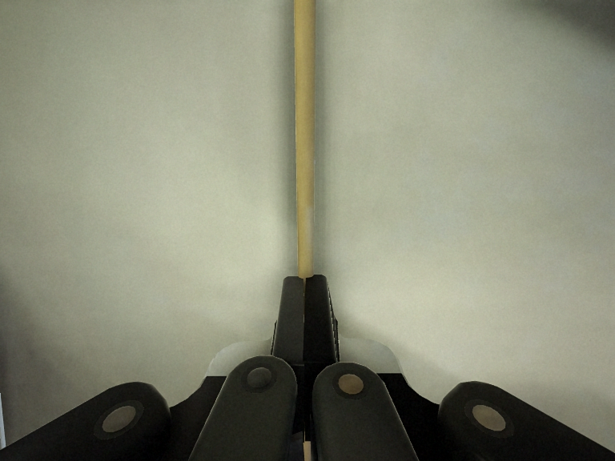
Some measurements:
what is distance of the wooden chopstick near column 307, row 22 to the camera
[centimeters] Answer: 6.4 centimeters
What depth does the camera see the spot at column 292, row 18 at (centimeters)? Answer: 8.0 centimeters
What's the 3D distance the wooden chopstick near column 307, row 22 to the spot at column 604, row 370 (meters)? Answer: 0.169 meters
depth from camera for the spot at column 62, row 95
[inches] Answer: 3.4 inches
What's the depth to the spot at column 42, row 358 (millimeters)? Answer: 114 millimeters
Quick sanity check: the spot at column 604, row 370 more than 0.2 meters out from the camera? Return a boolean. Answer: false
